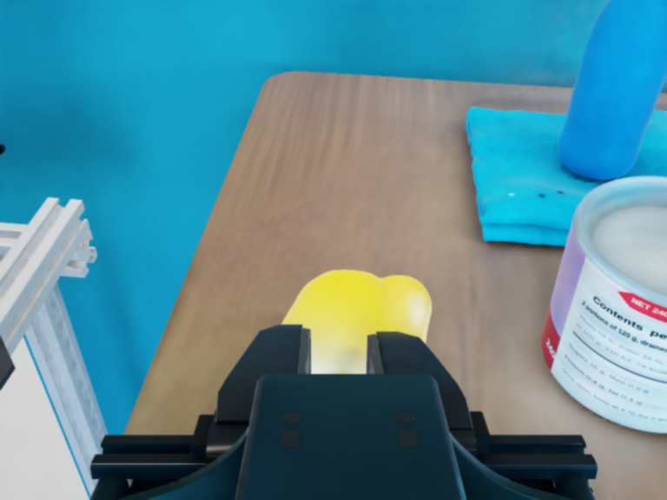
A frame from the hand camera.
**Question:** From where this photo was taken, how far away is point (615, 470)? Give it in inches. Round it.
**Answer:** Roughly 8 in.

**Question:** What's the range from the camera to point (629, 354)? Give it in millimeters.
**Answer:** The depth is 198 mm.

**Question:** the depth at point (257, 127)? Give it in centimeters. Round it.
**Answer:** Estimated at 36 cm.

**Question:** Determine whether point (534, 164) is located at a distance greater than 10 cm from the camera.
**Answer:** yes

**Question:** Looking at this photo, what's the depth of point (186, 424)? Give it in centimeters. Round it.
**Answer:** Estimated at 21 cm.

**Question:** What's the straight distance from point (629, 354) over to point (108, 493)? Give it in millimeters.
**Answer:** About 149 mm, straight-line.

